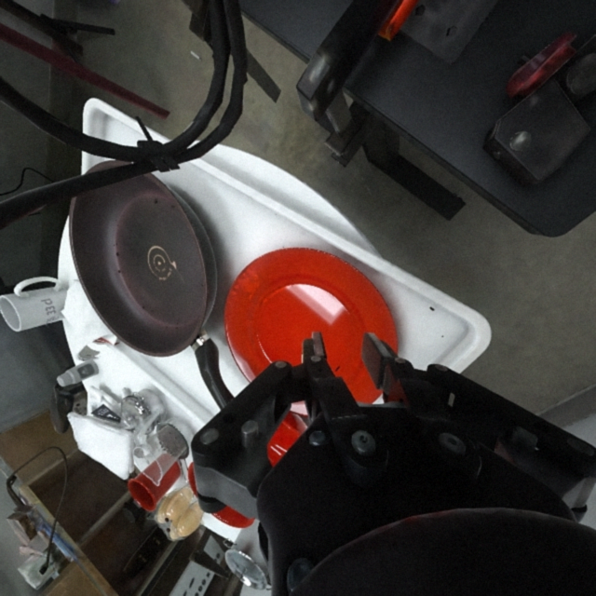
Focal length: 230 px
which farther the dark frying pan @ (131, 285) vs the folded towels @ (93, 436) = the folded towels
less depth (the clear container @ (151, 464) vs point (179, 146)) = point (179, 146)
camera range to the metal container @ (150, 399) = 21 in
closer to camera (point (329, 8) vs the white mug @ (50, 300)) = point (329, 8)
